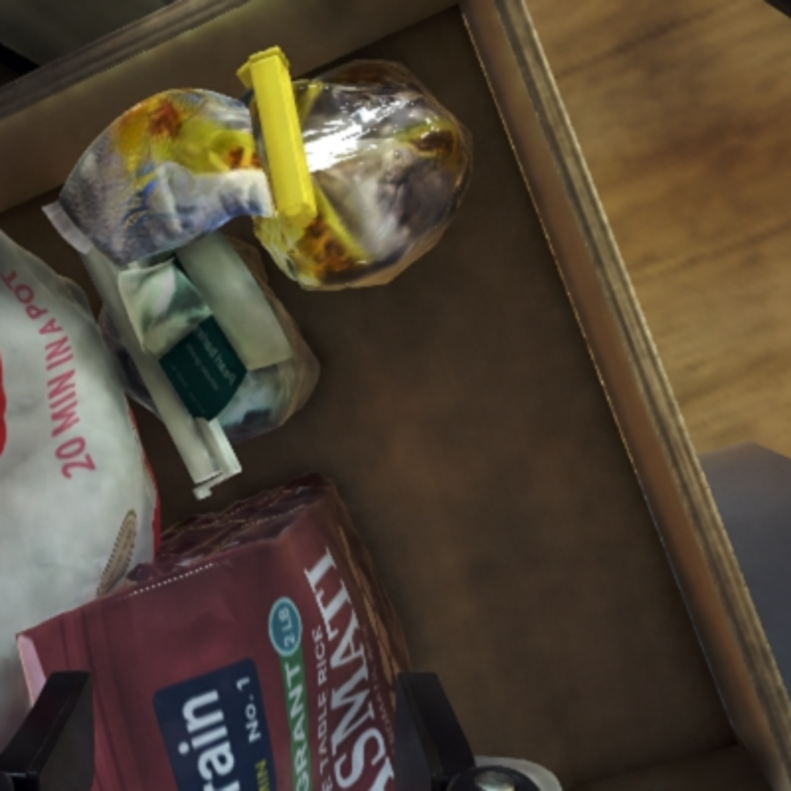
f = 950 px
The off-center distance of the clipped snack bag at <173, 163> from the gripper centerline is 2.5 centimetres left.
Measured from the fingertips, the point at <240, 62> is 25.3 centimetres away.
The fingertips would draw even with the clipped snack bag at <173, 163> after a forward move of 11.6 centimetres.
